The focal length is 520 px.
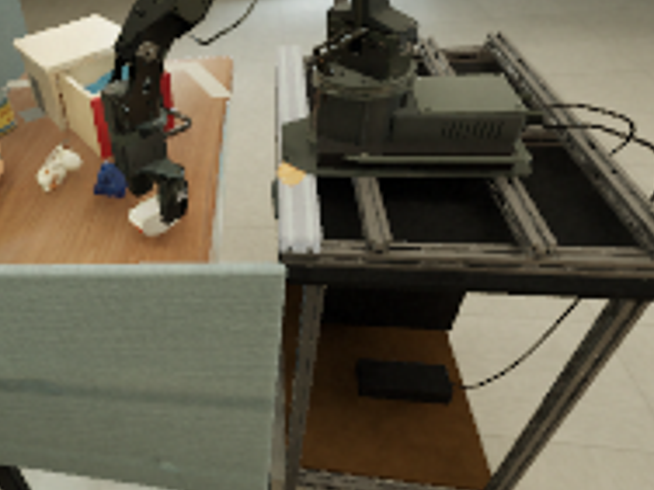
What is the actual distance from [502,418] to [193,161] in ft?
2.837

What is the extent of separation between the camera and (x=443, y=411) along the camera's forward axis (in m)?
1.014

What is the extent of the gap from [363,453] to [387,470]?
1.57 inches

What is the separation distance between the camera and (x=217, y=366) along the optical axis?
381mm

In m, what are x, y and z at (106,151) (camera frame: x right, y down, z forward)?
(-0.284, -0.123, 0.621)

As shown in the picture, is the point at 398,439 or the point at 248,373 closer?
the point at 248,373

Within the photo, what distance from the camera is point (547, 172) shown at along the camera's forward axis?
72.7cm

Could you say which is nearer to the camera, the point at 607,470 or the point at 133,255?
the point at 133,255

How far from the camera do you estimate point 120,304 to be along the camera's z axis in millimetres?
307

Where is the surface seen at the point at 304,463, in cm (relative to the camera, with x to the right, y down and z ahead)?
(-5.4, 35.4, 89.2)

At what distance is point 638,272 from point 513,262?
0.097 m

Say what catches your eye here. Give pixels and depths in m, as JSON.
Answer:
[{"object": "wooden cabinet", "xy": [53, 46], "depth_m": 0.655}]

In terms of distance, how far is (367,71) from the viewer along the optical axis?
0.592 metres

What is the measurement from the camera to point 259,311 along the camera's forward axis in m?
0.328

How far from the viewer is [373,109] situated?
60.4 centimetres

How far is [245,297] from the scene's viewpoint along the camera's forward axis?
31.5 centimetres

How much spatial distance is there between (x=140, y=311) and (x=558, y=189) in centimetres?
52.3

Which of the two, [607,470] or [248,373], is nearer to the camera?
[248,373]
